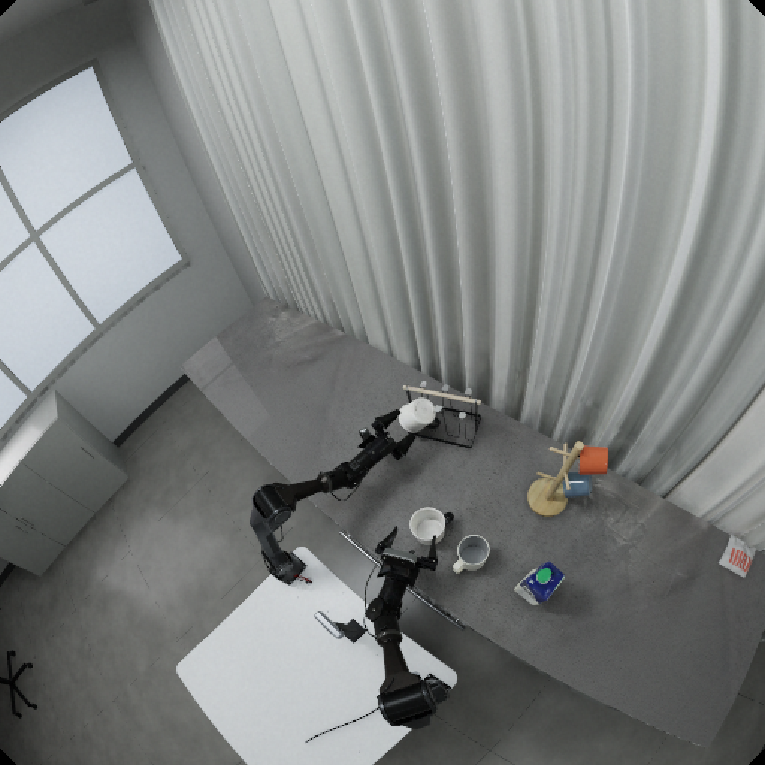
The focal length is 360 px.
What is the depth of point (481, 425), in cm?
120.1
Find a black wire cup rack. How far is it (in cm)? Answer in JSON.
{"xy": [478, 402], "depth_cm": 105.0}
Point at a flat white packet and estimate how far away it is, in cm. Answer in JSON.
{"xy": [738, 559], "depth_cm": 63.5}
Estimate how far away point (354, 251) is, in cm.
121.9
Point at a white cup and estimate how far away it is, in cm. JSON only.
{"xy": [416, 416], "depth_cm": 109.0}
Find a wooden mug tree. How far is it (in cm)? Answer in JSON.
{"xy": [544, 505], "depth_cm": 95.8}
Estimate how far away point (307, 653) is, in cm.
89.2
